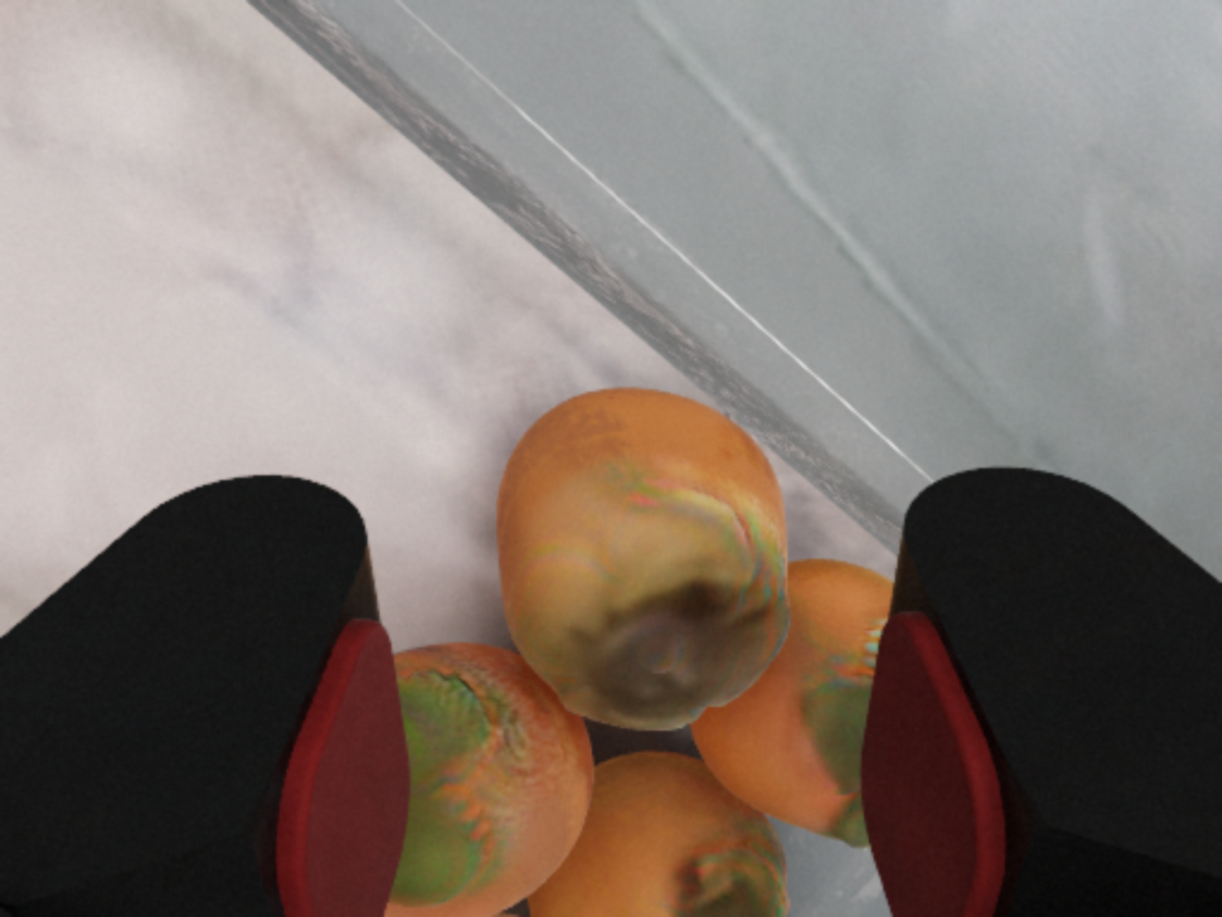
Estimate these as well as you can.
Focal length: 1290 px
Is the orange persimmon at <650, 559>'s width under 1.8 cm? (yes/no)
no

